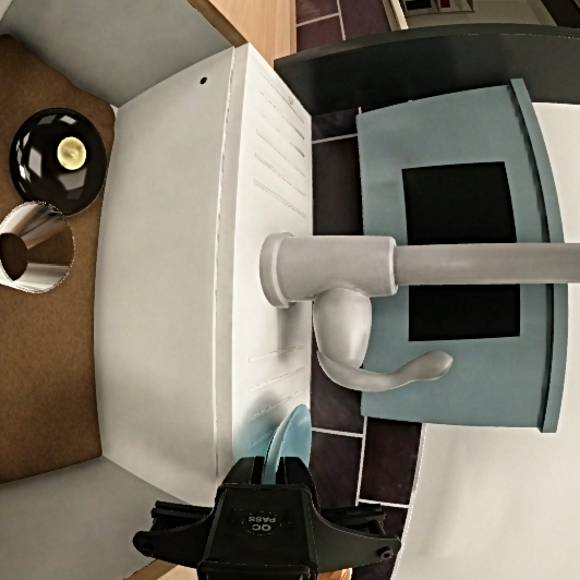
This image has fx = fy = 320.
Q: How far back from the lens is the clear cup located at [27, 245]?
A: 15.9 cm
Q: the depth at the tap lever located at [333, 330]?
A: 17.0 cm
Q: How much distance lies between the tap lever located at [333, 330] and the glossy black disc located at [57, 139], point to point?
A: 22.8 cm
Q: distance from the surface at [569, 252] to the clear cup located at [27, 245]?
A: 32.6 cm
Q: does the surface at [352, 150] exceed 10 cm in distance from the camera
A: Yes
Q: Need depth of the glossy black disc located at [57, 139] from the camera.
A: 16.4 cm
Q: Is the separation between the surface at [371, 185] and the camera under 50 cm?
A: Yes
